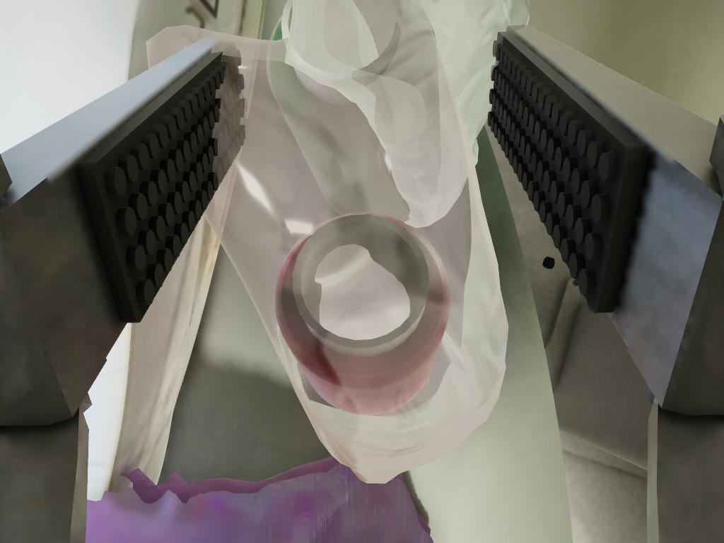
depth of the surface at <517, 396>
a) 22.9 cm
b) 10.4 cm
=> a
How far away does the surface at <561, 275> sit from the point where this was shot?
a) 112.0 cm
b) 63.5 cm
=> b
depth of the surface at <153, 466>
a) 57.5 cm
b) 32.6 cm
c) 101.4 cm
d) 18.5 cm
=> d
what depth is the surface at <87, 80> at
a) 40.2 cm
b) 15.9 cm
c) 63.9 cm
d) 25.3 cm
=> b
